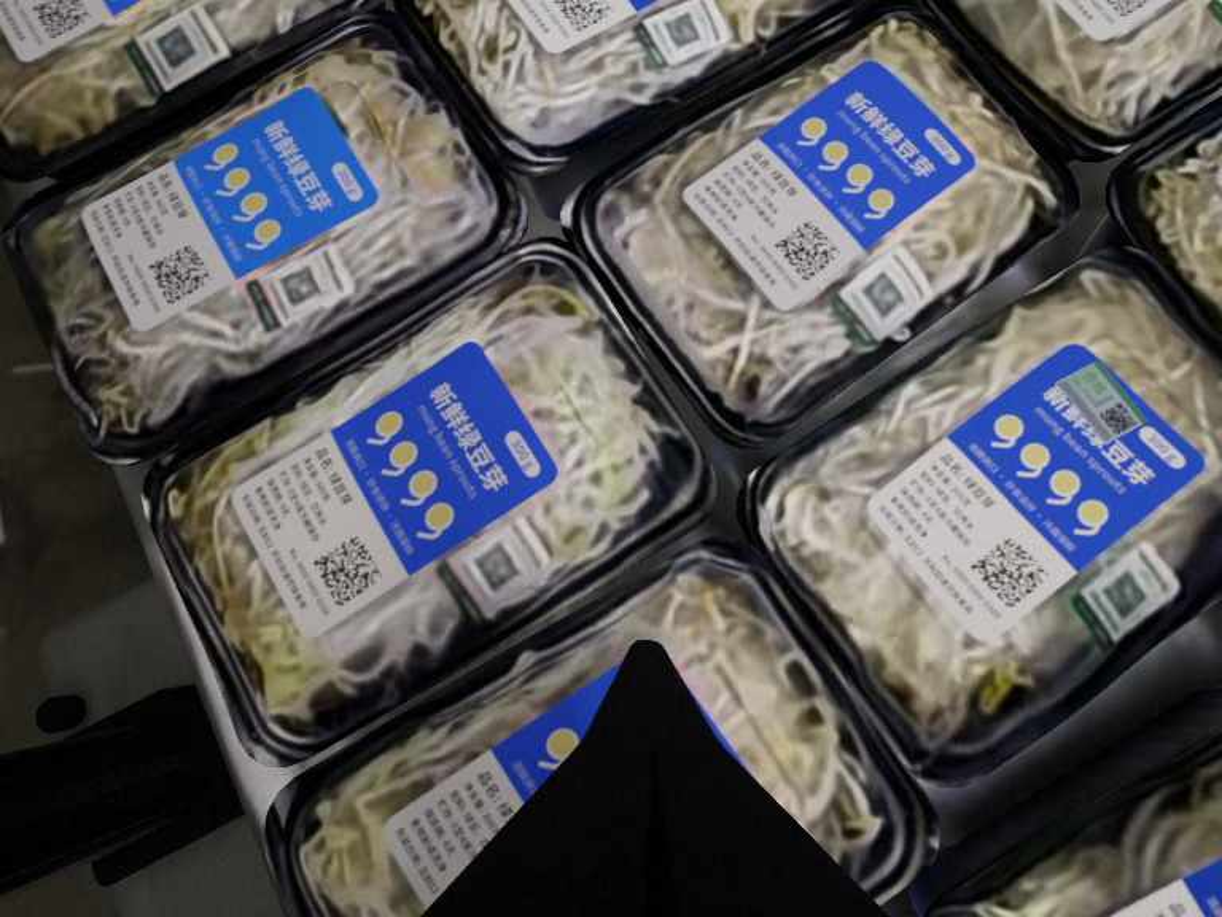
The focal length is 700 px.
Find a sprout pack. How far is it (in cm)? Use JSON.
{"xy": [368, 524], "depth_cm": 23.6}
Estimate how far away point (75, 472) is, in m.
1.099
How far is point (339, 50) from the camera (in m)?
0.276
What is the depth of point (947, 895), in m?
0.213
